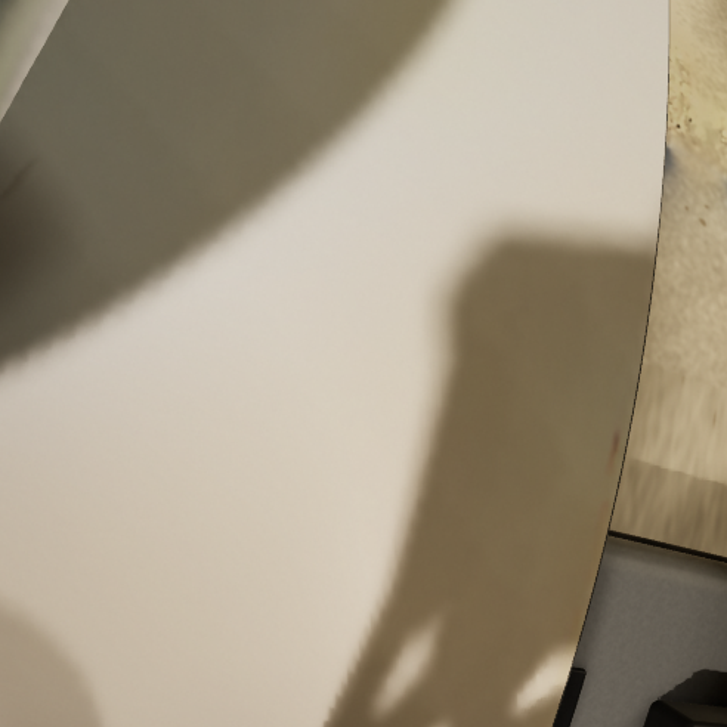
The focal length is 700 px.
Less than 20 centimetres from the camera: is that where the surface at [407, 328] is? Yes
What depth would a depth sensor at the camera report for the surface at [201, 352], in cm? About 15.4 centimetres
How much distance separates the camera from the surface at [256, 715], in cm? About 14.3 centimetres
Give me the depth of the surface at [355, 702]. (in cm) About 14.6 centimetres
Quick check: how far is the surface at [256, 715] from the surface at [355, 702], in cm? About 2.3 centimetres
